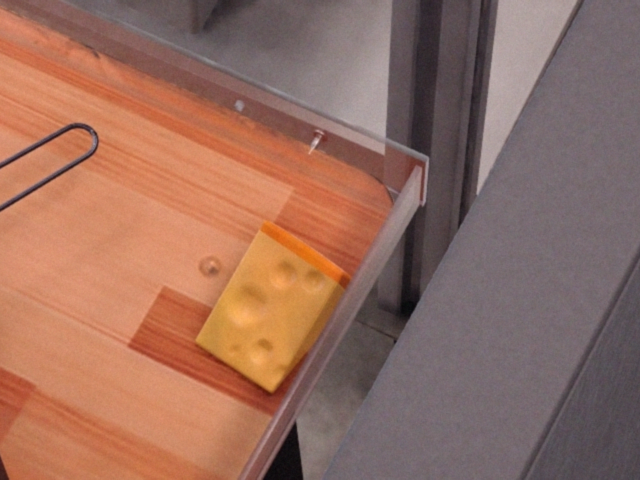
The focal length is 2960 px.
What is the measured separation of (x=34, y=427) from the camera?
1.15 m

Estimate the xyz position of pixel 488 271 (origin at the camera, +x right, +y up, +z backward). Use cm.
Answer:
(5.4, -1.0, -94.3)

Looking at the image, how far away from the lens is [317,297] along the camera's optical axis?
1.15m

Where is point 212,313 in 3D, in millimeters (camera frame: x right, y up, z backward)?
(-42, -29, -1159)

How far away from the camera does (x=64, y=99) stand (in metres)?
1.21

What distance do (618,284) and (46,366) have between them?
0.30 meters

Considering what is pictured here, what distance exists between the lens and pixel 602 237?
3.112 ft

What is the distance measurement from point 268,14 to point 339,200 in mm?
475

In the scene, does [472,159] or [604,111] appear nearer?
[604,111]

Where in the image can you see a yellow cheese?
(266, 332)

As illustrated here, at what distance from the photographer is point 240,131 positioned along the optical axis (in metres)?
1.21

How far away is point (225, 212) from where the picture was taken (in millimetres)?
1189

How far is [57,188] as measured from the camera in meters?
1.19

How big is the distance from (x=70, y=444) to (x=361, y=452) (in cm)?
25.5

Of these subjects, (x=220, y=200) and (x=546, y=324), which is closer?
(x=546, y=324)

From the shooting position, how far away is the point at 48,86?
121.4 cm

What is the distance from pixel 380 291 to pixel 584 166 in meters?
0.72

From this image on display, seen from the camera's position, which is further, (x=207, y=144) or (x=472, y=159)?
(x=472, y=159)
